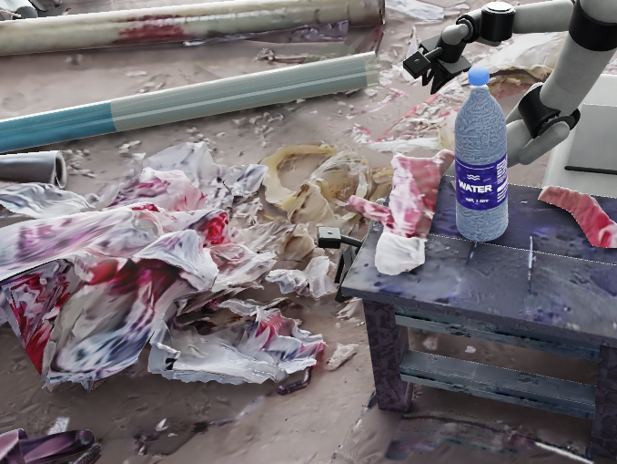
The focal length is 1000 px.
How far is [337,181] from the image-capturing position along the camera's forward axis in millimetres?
2193

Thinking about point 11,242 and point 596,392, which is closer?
point 596,392

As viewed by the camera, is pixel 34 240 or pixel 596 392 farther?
pixel 34 240

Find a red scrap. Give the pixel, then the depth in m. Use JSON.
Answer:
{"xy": [418, 197], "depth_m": 1.630}

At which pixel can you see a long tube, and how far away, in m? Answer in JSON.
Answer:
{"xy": [213, 95], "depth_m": 2.429}

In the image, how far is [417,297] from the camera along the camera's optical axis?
1.485 meters

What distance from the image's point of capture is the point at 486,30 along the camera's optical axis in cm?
195.3

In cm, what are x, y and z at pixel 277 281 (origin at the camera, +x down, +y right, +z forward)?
(9.5, -6.1, 193.8)

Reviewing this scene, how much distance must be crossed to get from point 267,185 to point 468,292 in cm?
82.7

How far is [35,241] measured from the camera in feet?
6.594

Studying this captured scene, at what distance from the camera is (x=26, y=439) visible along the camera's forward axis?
176.4 cm

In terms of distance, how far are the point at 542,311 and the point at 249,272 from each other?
0.698 metres

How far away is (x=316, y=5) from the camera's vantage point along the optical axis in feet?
8.670

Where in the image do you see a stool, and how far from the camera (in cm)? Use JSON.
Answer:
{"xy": [515, 290], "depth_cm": 147.3}

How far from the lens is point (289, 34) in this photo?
268.3cm

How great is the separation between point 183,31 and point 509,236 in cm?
142.8

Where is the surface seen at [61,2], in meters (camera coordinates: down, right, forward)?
(-0.690, -0.744, 3.017)

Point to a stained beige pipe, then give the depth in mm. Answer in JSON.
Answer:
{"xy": [184, 18], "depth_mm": 2703}

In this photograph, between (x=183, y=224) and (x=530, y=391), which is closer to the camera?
(x=530, y=391)

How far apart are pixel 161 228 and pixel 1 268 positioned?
33.6 centimetres

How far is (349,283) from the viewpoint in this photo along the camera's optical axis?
152.7 cm
